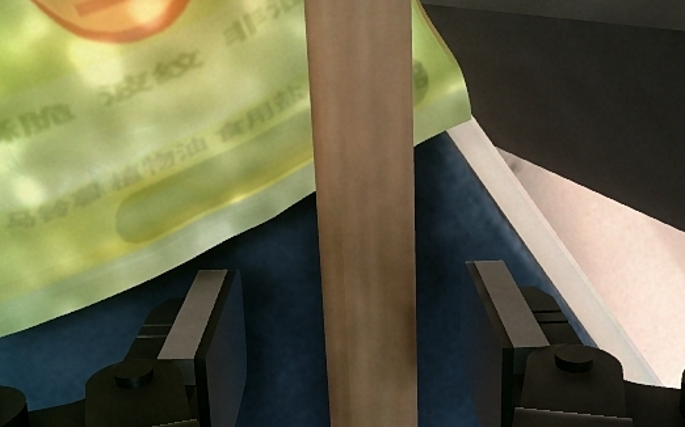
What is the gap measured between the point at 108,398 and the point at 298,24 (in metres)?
0.062

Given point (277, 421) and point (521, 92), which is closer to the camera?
point (277, 421)

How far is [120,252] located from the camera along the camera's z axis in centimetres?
14.7

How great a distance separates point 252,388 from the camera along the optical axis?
17.2 cm

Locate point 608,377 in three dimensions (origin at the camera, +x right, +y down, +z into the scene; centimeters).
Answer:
(3.3, 2.0, 11.0)

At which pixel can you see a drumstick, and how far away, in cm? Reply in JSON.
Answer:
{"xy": [379, 4], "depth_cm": 12.2}

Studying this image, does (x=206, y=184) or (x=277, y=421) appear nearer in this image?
(x=206, y=184)

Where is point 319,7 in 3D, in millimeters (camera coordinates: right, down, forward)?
(-3, -29, 124)

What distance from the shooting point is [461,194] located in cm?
17.3

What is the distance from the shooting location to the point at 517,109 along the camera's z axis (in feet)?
1.913

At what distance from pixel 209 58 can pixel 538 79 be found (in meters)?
0.403

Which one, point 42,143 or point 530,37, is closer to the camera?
point 42,143

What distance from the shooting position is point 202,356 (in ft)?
0.399

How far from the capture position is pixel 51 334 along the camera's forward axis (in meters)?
0.160

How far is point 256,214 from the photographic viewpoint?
0.152 metres

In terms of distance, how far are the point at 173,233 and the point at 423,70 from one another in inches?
2.00

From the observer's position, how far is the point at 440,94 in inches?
6.20
